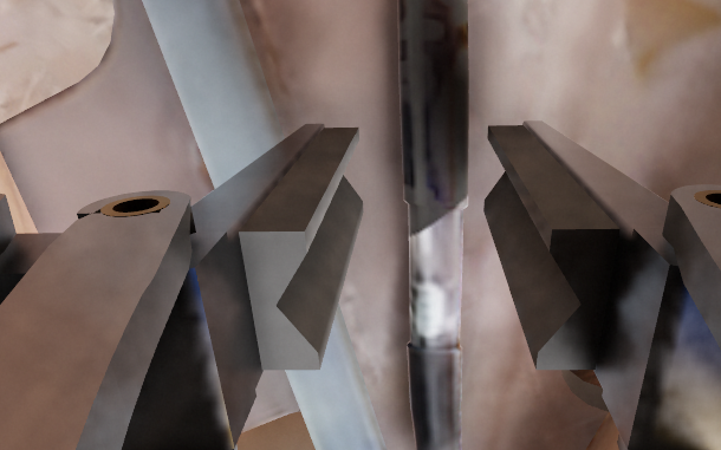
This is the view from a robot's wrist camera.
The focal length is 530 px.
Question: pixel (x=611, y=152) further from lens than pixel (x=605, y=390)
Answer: Yes.

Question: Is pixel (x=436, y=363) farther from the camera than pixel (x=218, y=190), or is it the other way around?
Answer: Pixel (x=436, y=363).

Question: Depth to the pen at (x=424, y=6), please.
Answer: 116 millimeters.

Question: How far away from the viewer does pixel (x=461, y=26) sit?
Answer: 118 millimeters.

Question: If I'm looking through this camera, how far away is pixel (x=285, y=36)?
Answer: 132 millimeters.

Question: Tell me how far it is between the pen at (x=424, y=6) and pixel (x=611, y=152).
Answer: 58 millimeters.

